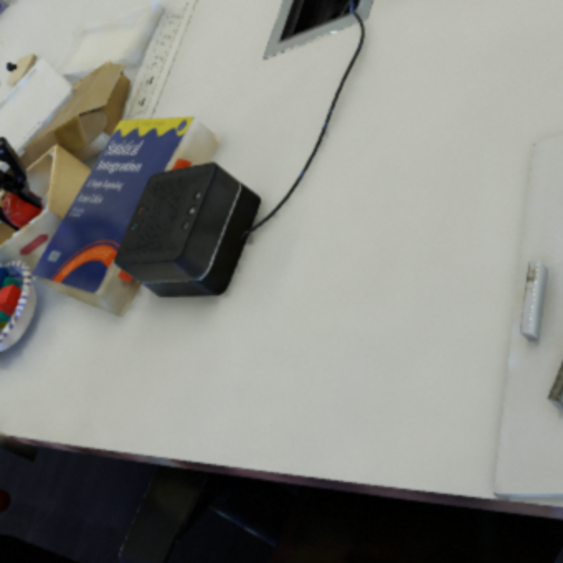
Seen from the camera, of the spot at pixel column 89, row 240 and the spot at pixel column 553, row 464 the further one is the spot at pixel column 89, row 240.
In the real scene, the spot at pixel column 319, row 529 and the spot at pixel column 18, row 134 are separated by 76 cm, point to point.
Along the camera's viewing axis, the spot at pixel column 20, row 436 is 105 cm out.
